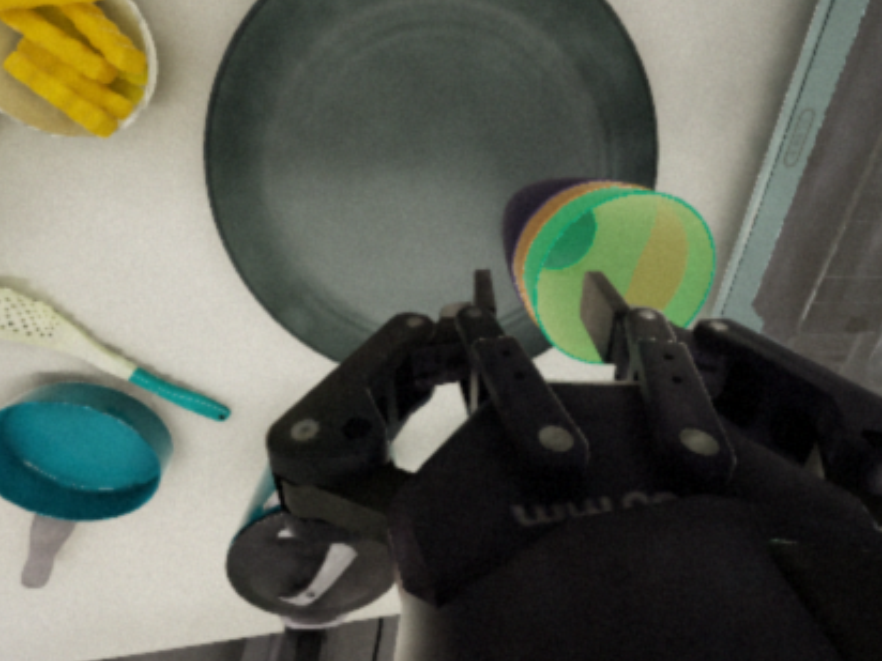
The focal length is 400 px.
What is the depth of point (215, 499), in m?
0.343
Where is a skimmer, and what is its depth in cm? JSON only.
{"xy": [86, 347], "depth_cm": 26.6}
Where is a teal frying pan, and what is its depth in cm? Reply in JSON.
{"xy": [120, 456], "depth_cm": 31.0}
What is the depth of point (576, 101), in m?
0.242
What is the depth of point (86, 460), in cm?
30.8
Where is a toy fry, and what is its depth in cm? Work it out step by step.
Location: (20, 63)
Edge pixels: (8, 57), (113, 132)
Size in the image = √((113 − 8)² + (132 − 57)²) = 129 px
True size ≈ 5.7 cm
Depth = focal length × true size ÷ size in the image = 400 × 5.7 ÷ 129 = 17.7 cm
